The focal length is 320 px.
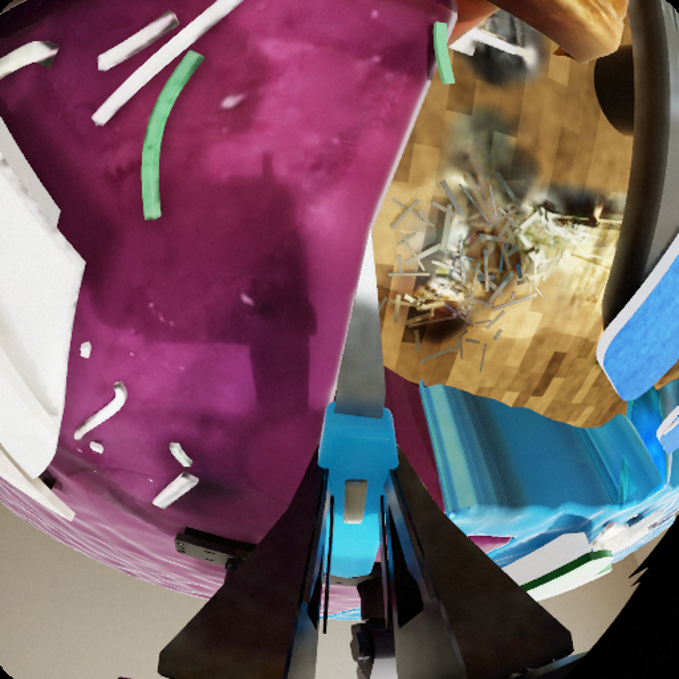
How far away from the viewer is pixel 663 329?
169mm

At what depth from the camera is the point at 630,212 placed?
6.38 inches

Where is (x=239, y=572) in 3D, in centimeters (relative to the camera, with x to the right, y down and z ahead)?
(-1.9, 4.4, 4.9)

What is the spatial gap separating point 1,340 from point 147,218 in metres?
0.125

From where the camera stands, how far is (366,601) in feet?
1.083

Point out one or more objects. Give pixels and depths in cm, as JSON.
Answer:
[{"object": "blue utility knife", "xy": [356, 406], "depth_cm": 8.2}]

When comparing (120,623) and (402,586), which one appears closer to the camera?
(402,586)

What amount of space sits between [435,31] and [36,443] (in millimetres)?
359

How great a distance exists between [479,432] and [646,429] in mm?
528

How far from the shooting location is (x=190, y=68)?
0.080 m

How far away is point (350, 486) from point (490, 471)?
1.012 ft

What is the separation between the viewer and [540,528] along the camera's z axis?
331mm

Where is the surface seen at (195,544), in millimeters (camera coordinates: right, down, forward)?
(-167, 238, 299)

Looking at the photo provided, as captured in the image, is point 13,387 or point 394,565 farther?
point 13,387

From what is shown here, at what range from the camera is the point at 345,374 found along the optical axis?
3.02 inches

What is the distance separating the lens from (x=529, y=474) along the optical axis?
34.4 centimetres

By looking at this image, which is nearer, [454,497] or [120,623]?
[454,497]

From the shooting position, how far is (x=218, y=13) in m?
0.068
